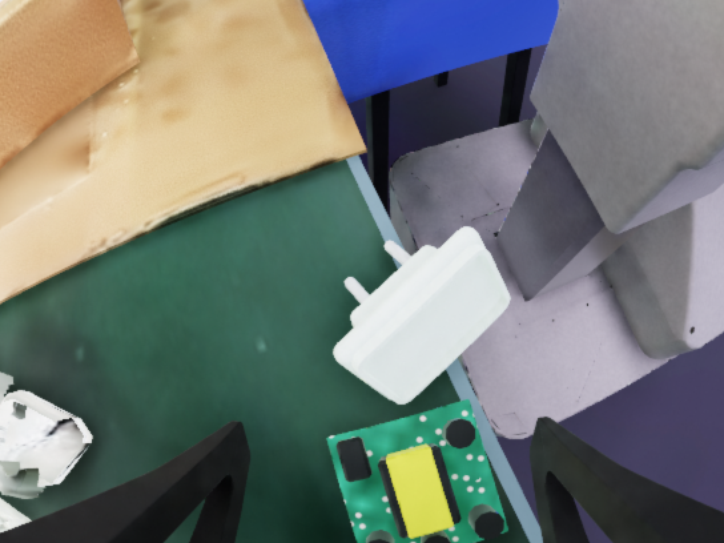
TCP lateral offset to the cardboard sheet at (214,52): left 8.7 cm
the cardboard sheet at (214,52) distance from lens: 18.8 cm
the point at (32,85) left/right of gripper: left
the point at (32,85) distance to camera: 15.0 cm
